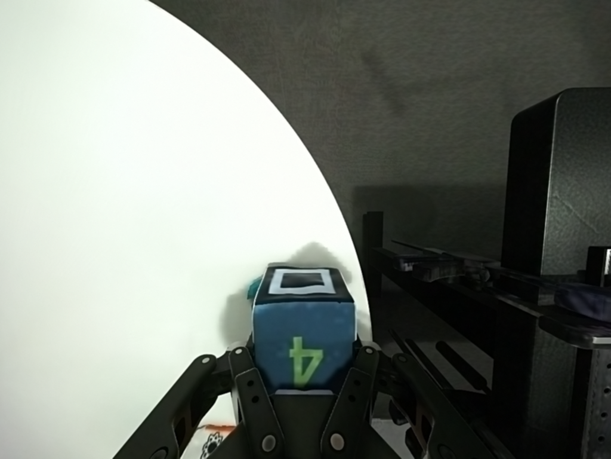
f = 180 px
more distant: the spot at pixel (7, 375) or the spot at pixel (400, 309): spot at pixel (400, 309)
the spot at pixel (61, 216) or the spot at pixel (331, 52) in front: spot at pixel (61, 216)
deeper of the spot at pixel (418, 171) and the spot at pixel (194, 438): spot at pixel (418, 171)
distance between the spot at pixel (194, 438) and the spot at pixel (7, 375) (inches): 10
